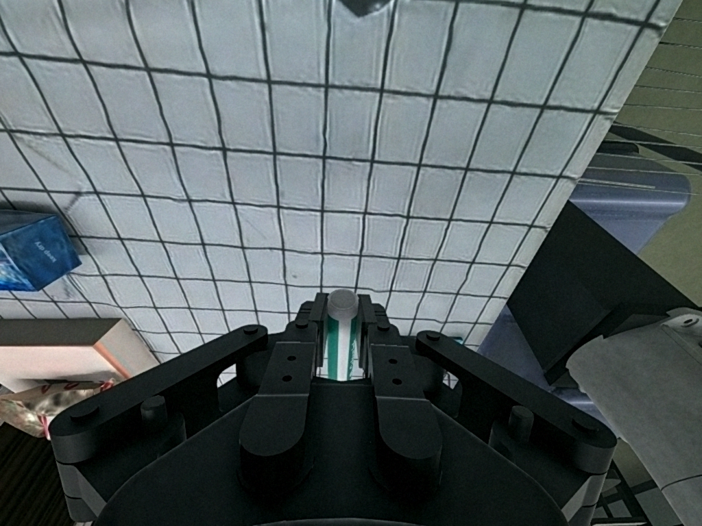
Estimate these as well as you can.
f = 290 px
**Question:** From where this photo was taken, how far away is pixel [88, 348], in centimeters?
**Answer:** about 31.4 cm

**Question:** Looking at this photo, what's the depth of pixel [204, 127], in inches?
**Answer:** about 8.2 in

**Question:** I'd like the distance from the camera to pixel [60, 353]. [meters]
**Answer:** about 0.321 m

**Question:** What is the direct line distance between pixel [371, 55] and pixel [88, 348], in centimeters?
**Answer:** about 39.9 cm

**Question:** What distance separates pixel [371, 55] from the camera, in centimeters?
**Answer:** about 17.8 cm

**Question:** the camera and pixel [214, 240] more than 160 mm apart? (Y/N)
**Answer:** Y

